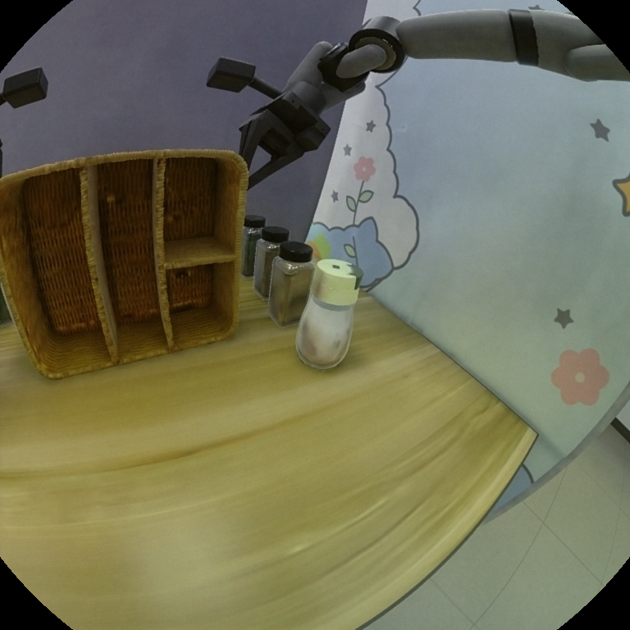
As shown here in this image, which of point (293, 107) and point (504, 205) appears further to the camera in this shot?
point (504, 205)

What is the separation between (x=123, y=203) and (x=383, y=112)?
0.46 meters

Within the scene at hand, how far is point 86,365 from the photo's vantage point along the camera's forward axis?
0.730ft

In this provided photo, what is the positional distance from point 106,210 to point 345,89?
302mm

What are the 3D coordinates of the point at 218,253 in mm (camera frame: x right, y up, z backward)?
(-99, 63, -265)

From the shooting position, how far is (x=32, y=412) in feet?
0.51

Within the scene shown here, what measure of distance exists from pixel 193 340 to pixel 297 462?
183mm

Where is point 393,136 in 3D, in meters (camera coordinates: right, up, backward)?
(0.140, 0.318, -0.402)

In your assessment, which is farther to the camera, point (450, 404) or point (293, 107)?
point (450, 404)

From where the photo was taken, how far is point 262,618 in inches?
3.57

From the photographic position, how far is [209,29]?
0.27m

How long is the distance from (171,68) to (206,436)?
558 millimetres

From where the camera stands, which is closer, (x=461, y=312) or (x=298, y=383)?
(x=298, y=383)

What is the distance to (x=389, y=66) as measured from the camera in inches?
8.09

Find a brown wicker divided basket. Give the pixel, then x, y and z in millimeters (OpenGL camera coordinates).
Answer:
(130, 277), at (-219, 44, -272)

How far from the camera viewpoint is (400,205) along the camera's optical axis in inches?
16.34

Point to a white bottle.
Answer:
(321, 343)

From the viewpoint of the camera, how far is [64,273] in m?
0.21

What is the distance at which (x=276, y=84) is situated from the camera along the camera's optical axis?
39.9 centimetres
